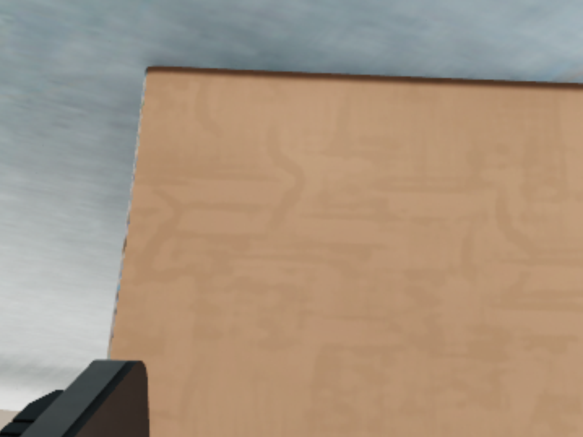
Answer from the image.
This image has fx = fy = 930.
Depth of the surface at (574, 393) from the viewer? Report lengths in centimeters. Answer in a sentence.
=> I'd estimate 16.6 cm.
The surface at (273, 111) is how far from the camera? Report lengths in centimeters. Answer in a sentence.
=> Its depth is about 19.1 cm.
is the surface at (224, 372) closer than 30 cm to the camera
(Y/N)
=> Y.
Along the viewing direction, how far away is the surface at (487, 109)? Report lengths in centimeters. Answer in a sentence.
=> The camera is 18.6 cm from the surface at (487, 109).
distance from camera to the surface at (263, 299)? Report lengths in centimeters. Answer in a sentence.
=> I'd estimate 17.8 cm.
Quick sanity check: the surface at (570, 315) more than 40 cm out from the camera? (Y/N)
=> N.
